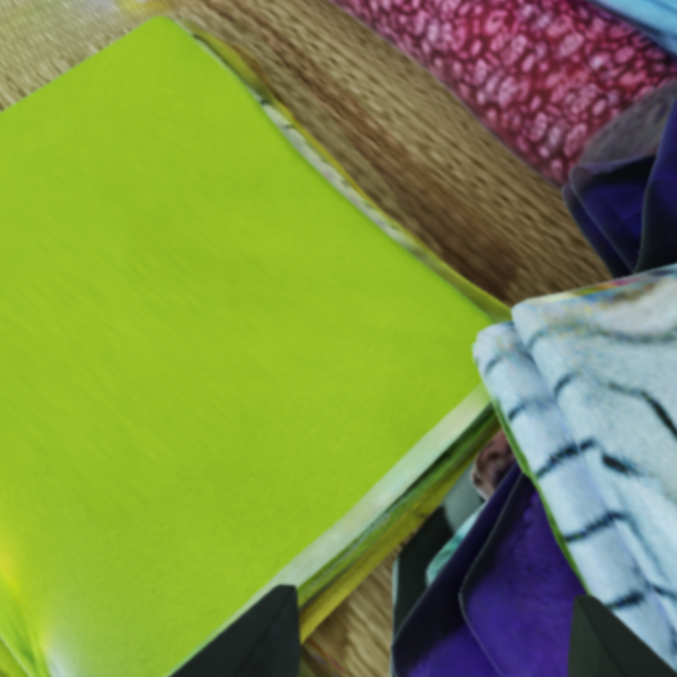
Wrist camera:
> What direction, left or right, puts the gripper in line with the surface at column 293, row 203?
Left
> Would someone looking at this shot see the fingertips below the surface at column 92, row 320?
Yes
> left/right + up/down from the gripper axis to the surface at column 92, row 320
Left 15.1 centimetres; down 2.9 centimetres
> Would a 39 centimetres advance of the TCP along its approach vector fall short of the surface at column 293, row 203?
No
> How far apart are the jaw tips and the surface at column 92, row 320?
Roughly 25.8 centimetres
